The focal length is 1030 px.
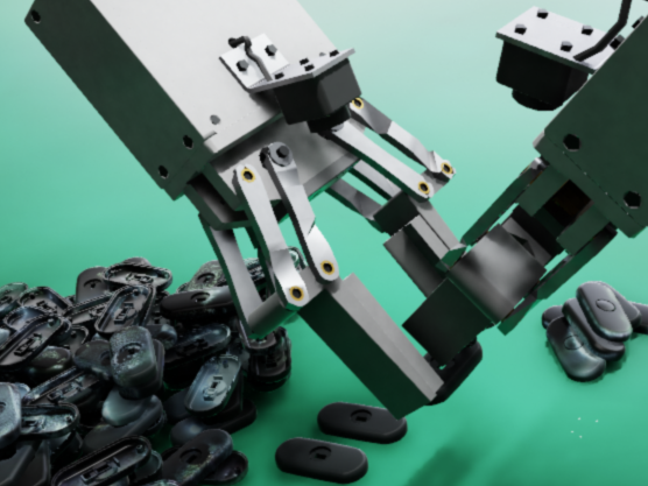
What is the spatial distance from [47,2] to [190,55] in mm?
58

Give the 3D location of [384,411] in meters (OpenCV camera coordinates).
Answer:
(0.029, 0.081, 0.498)

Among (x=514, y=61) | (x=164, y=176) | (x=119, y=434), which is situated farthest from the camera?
(x=119, y=434)

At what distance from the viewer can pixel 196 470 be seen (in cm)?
47.2

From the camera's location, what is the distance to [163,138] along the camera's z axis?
0.391 m

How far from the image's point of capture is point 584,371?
1.649ft

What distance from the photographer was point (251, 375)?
1.745 ft

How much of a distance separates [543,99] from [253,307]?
140 millimetres

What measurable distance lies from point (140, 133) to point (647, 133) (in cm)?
20.2

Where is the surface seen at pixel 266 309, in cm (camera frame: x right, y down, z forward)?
(-2.1, 2.4, 38.0)

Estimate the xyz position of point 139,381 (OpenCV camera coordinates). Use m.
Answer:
(-0.085, 0.064, 0.481)

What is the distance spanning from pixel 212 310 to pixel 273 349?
0.139 feet

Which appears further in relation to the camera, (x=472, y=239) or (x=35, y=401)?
(x=35, y=401)

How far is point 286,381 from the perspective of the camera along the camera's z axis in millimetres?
525

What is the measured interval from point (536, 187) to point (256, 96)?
139mm

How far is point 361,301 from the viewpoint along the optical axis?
1.295 feet

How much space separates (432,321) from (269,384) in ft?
0.517

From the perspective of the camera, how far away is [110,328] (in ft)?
1.762

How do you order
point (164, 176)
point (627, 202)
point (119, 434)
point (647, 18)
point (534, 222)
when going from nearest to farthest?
point (647, 18)
point (627, 202)
point (534, 222)
point (164, 176)
point (119, 434)

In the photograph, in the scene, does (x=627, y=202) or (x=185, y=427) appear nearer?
(x=627, y=202)

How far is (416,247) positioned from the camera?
43.8cm

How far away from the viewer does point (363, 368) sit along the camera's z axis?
40.0 centimetres
